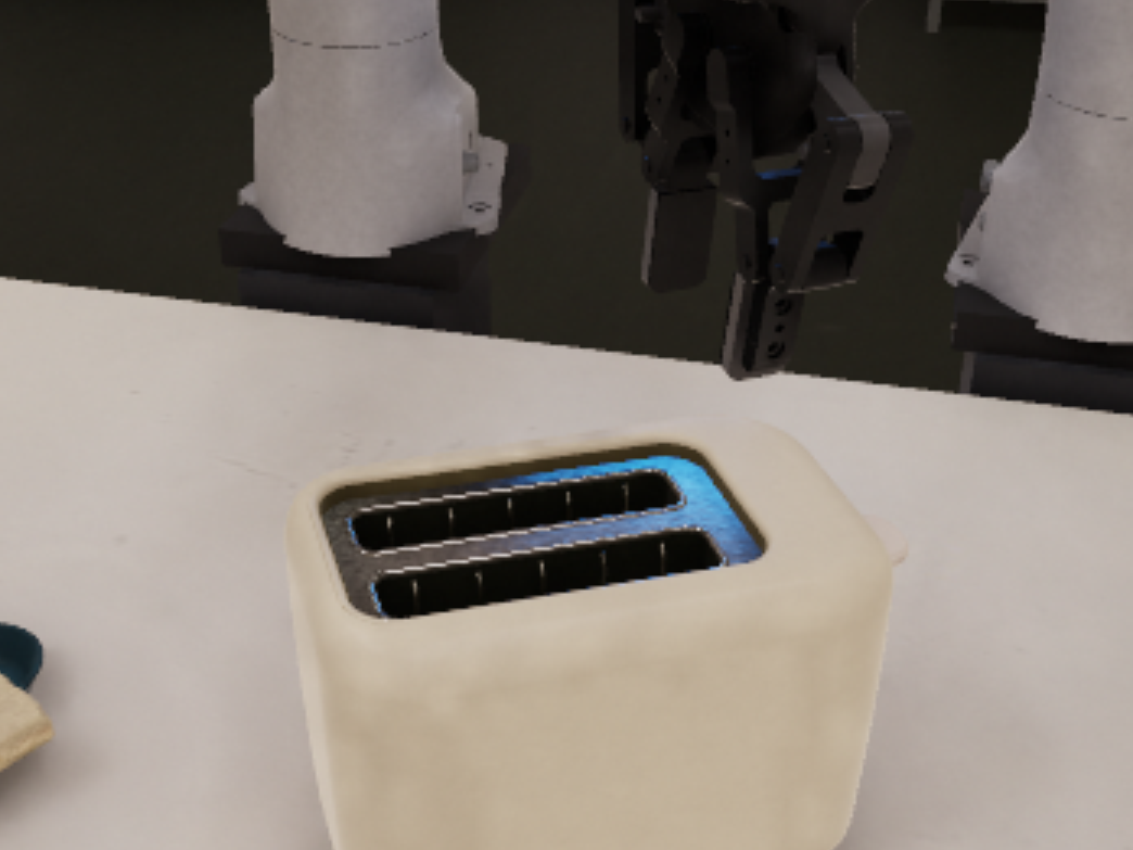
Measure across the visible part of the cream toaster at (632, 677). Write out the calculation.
Physical size ≈ 21.5 cm
Opposite edges: (307, 726), (885, 640)
Apparent size = √((885 - 307)² + (726 - 640)²) = 584 px
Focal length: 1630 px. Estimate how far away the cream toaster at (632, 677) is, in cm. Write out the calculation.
Distance = focal length × physical size / apparent size = 1630 × 21.5 / 584 = 60.0 cm
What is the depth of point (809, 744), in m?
0.62
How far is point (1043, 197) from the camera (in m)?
1.01
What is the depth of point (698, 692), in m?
0.59
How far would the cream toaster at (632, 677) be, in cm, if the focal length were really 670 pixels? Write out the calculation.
Distance = focal length × physical size / apparent size = 670 × 21.5 / 584 = 24.7 cm
